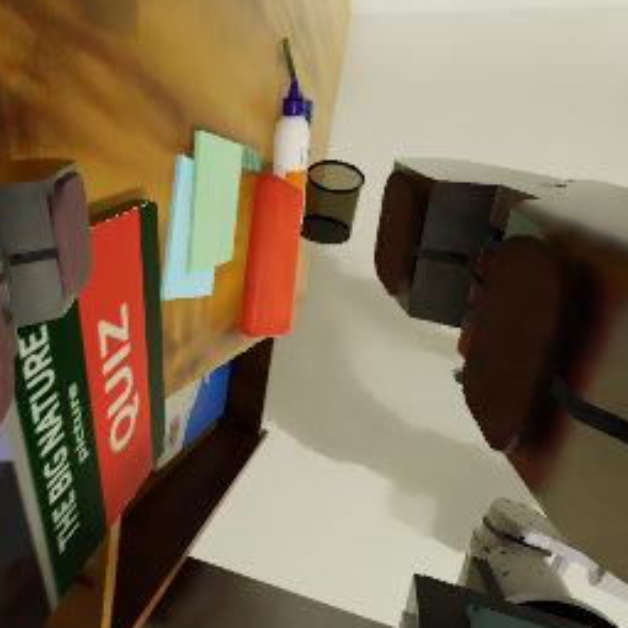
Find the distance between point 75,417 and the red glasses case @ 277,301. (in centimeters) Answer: That's roughly 31.7 cm.
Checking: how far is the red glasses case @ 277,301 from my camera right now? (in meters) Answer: Depth: 0.505 m.
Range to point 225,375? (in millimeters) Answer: The depth is 875 mm.
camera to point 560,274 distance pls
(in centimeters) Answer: 6.5 cm from the camera.
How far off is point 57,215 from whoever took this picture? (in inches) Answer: It's about 4.0 in away.
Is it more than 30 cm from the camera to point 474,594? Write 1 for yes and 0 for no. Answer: 1
